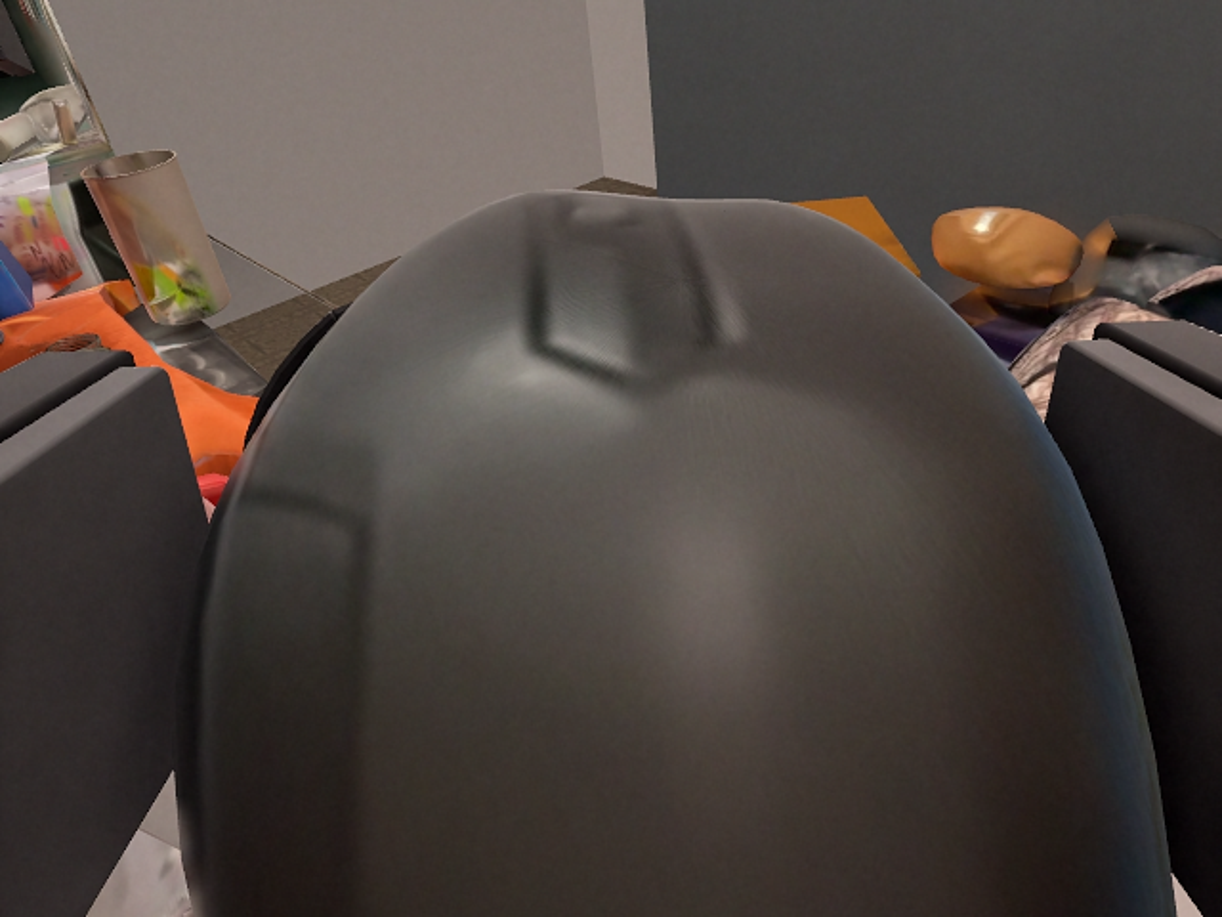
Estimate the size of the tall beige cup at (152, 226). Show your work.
Real size ≈ 15.2 cm
Opposite edges: (124, 154), (190, 322)
Apparent size = √((190 - 124)² + (322 - 154)²) = 180 px
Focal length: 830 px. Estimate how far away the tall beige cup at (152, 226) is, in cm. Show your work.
Distance from the camera = focal length × real size / apparent size = 830 × 15.2 / 180 = 70.1 cm
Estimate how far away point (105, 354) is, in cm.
6.0
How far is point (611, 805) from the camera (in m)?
0.03
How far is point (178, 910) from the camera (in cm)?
22.7
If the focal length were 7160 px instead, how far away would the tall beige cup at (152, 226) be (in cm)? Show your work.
Distance from the camera = focal length × real size / apparent size = 7160 × 15.2 / 180 = 604.6 cm
